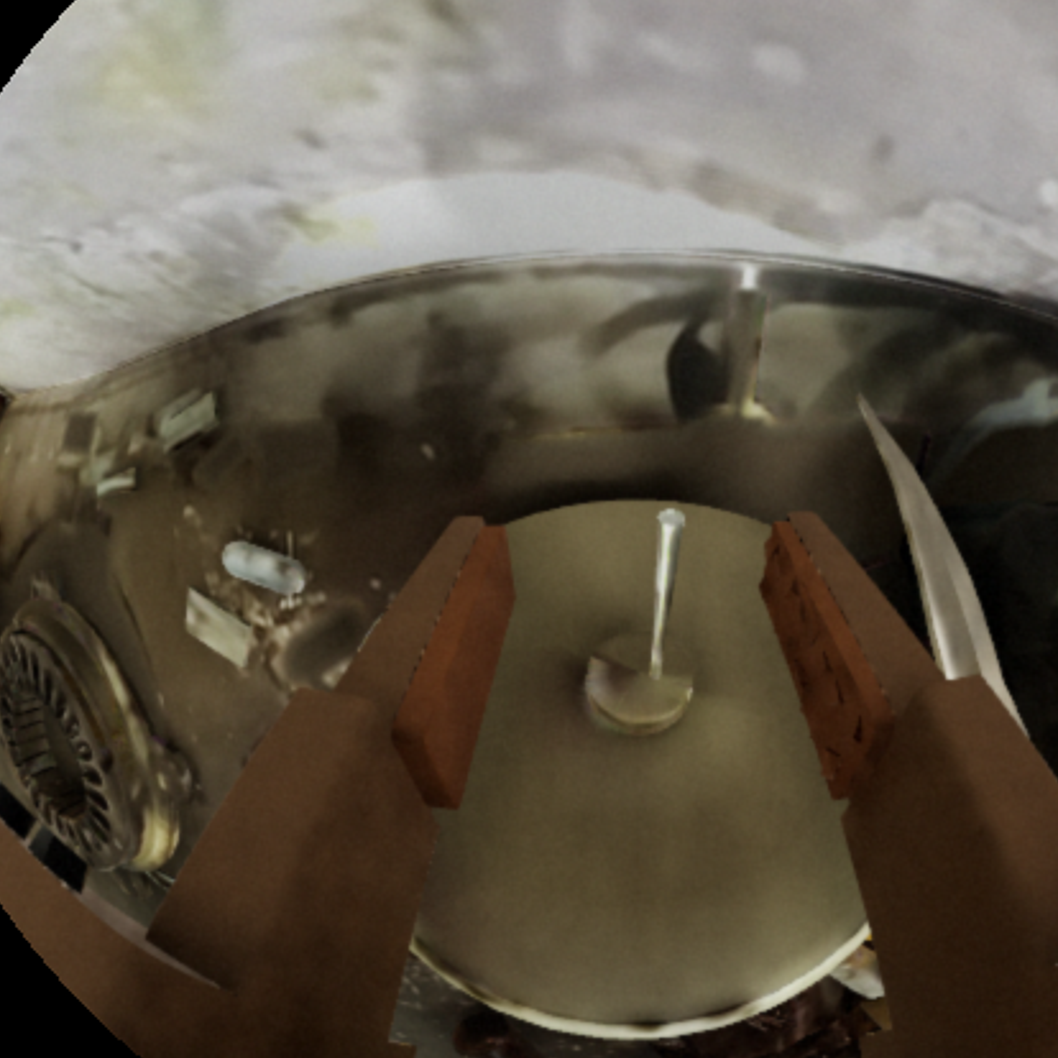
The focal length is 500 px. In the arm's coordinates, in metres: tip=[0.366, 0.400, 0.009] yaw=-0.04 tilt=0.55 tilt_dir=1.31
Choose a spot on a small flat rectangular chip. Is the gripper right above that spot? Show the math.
Small flat rectangular chip: at (236, 637)
Going straight down, the gripper lands at: (608, 554)
Offset right in the picture ≈ -0.107 m
Offset up in the picture ≈ -0.027 m
Picture right, in the arm's axes = (cos(yaw), sin(yaw)) = (cos(-0.04), sin(-0.04)) = (0.999, -0.040)
Picture up, in the arm's axes = (-sin(yaw), cos(yaw)) = (0.040, 0.999)
Move = offset right × picture right + offset up × picture up = -0.107 × (0.999, -0.040) + (-0.027) × (0.040, 0.999) = (-0.108, -0.023) m
New position = tip + move = (0.366, 0.400) + (-0.108, -0.023) = (0.258, 0.377) m
Length of the move = √((-0.108)² + (-0.023)²) = 0.110 m
Lined up (within 0.02 m)? 0.110 ≥ 0.02, so no
